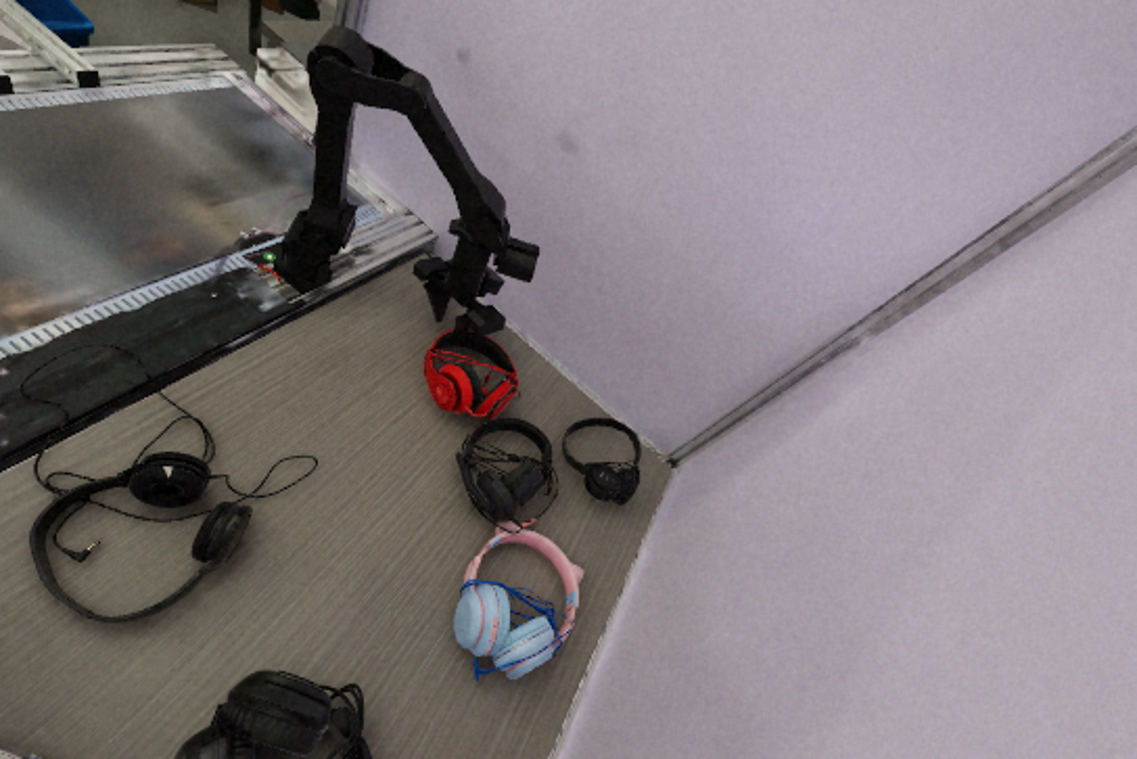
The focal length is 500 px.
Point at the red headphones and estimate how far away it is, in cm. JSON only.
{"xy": [456, 392], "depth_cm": 81.9}
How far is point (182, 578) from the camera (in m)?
0.569
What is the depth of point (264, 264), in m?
0.838
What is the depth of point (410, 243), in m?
1.048
